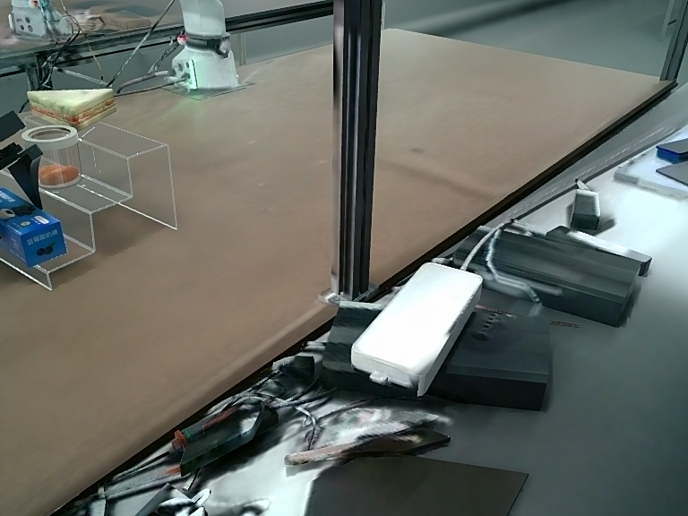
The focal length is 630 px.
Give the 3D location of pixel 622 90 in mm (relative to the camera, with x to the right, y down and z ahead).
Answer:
(822, -496, 1849)

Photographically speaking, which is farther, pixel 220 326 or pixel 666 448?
pixel 220 326

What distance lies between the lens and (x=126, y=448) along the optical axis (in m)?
0.662

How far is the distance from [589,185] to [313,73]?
1.008 m

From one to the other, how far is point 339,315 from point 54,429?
34.8 centimetres

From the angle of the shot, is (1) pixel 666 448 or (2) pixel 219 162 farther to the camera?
(2) pixel 219 162

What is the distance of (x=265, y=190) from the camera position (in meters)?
1.220

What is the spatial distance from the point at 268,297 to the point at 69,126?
438 mm

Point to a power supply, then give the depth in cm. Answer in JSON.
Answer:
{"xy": [559, 264], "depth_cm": 89.7}

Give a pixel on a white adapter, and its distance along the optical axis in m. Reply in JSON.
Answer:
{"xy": [384, 358], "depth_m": 0.663}

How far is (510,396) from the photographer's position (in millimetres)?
710

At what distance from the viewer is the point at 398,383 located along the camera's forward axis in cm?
66.0

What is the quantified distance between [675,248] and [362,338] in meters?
0.643

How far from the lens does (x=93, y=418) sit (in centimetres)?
70.5

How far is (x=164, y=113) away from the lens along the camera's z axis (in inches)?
62.83

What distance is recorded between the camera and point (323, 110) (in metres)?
1.637

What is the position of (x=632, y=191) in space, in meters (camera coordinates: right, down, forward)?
(0.566, -0.131, 1.229)

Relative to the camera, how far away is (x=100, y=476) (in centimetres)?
62.8

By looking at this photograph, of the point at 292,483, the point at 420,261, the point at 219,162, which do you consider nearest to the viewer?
the point at 292,483

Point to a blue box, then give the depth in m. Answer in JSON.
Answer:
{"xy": [38, 242], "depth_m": 0.906}
